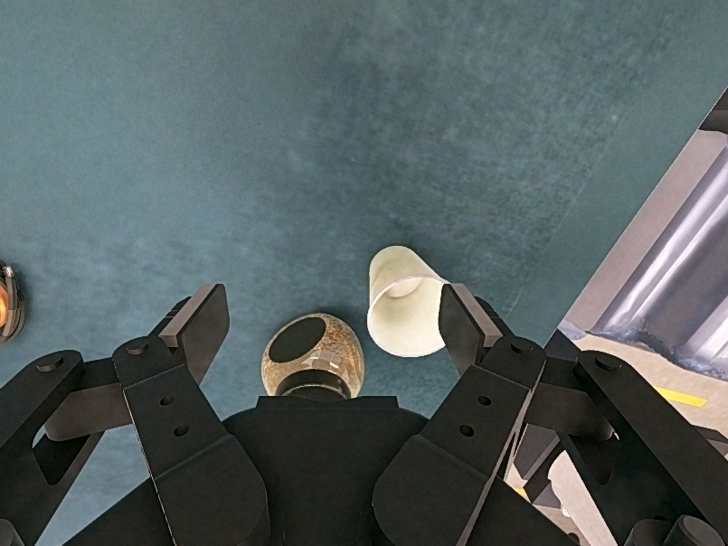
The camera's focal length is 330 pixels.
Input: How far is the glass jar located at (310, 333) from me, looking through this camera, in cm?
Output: 30.1 centimeters
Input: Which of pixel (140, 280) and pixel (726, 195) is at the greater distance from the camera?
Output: pixel (726, 195)
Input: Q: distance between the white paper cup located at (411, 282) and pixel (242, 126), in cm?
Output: 20.6 centimeters
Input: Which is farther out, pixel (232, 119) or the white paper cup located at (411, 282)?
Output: the white paper cup located at (411, 282)
